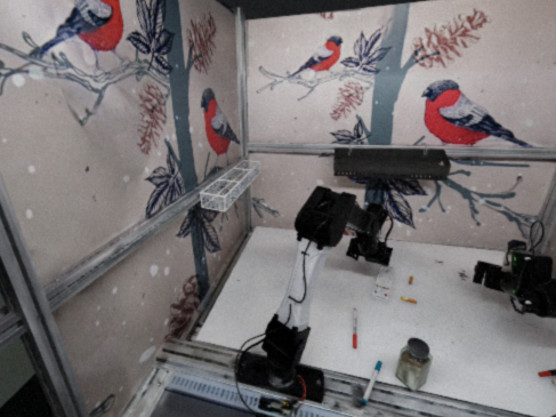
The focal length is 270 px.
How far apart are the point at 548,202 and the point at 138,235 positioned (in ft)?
4.70

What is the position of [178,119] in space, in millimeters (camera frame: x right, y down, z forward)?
(-278, -247, 716)

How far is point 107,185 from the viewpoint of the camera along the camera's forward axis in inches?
19.17

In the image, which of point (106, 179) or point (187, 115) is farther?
point (187, 115)

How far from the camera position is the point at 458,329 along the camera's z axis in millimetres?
850

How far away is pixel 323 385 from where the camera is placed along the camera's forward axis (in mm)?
658

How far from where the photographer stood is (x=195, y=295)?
0.91 meters

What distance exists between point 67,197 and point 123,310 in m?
0.28

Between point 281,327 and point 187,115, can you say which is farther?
point 187,115

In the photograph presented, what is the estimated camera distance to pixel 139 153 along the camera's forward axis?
570 millimetres

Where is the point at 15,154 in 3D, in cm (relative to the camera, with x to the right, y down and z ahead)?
(-34.6, -7.1, 32.1)

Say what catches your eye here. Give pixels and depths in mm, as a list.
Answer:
- white remote control (385, 289): 963 mm
- glass jar (413, 376): 661 mm

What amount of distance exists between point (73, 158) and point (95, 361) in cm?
37.7

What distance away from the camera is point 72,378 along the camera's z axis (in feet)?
1.34

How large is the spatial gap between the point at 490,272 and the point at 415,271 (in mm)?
259

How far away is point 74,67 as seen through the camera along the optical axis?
0.39 metres

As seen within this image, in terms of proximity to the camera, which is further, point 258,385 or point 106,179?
point 258,385

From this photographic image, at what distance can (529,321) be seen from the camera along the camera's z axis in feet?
2.93
